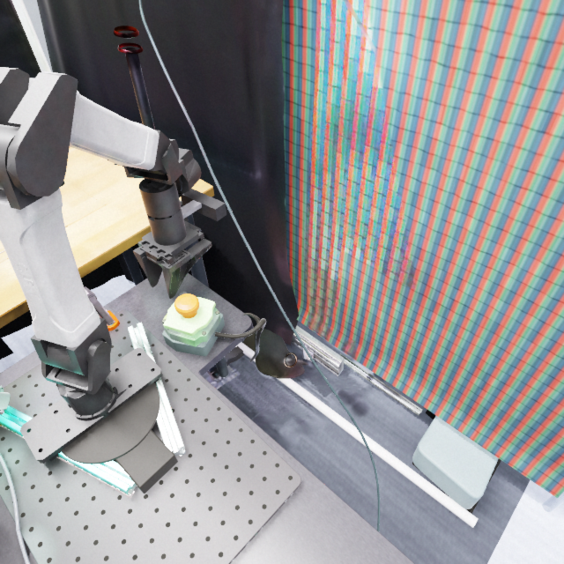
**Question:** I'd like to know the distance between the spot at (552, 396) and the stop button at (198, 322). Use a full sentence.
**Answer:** Measured in 3D, the distance from the spot at (552, 396) to the stop button at (198, 322) is 88 cm.

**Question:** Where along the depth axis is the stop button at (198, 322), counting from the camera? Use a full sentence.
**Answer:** The camera sees the stop button at (198, 322) at a depth of 75 cm.

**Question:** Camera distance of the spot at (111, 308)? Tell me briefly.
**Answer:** The spot at (111, 308) sits 85 cm from the camera.

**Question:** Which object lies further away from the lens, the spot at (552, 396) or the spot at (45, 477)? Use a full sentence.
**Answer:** Between the spot at (552, 396) and the spot at (45, 477), the object deeper in the scene is the spot at (552, 396).

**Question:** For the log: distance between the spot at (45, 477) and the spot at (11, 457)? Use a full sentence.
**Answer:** The straight-line distance between the spot at (45, 477) and the spot at (11, 457) is 7 cm.

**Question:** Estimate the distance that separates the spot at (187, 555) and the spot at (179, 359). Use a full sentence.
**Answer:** A string stretched from the spot at (187, 555) to the spot at (179, 359) would measure 29 cm.

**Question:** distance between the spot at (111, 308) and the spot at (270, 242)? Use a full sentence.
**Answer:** The spot at (111, 308) and the spot at (270, 242) sit about 64 cm from each other.

